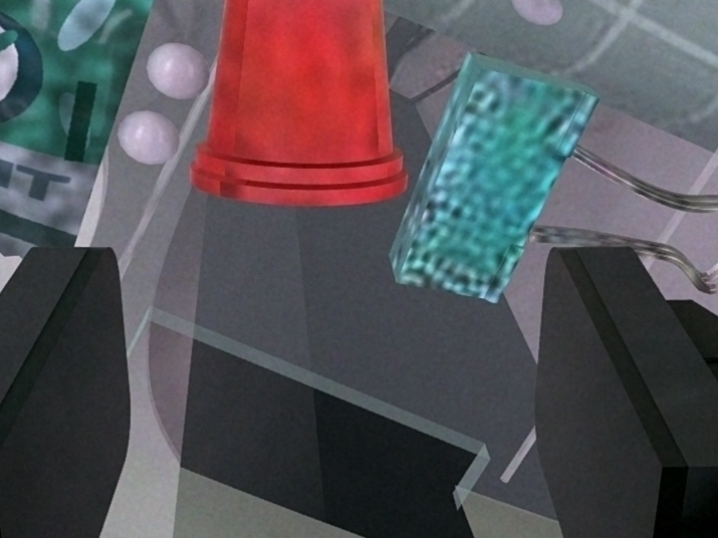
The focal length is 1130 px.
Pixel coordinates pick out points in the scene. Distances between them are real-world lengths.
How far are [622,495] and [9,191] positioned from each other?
113 millimetres

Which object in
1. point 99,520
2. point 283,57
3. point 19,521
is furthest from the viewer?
point 283,57

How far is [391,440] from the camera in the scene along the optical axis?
1.435ft

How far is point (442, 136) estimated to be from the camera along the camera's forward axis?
0.546ft

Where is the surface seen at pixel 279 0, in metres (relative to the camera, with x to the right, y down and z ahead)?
(-0.010, -0.033, 0.140)

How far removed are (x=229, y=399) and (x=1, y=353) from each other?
49.1 cm

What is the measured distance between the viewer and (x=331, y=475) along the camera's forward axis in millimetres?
392

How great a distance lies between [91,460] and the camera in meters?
0.09

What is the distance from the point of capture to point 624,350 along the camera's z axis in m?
0.08

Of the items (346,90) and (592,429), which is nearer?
(592,429)

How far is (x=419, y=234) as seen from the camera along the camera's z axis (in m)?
0.17

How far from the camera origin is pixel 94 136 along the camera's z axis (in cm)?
16.0

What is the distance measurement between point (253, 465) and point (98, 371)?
1.263 ft

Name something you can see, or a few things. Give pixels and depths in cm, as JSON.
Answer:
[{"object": "teal binder clip", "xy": [516, 146], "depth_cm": 16.5}, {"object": "red cup", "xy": [276, 137], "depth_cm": 14.3}]

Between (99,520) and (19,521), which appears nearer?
(19,521)

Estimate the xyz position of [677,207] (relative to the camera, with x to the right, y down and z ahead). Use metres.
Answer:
(0.049, -0.009, 0.174)

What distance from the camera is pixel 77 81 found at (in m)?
0.16
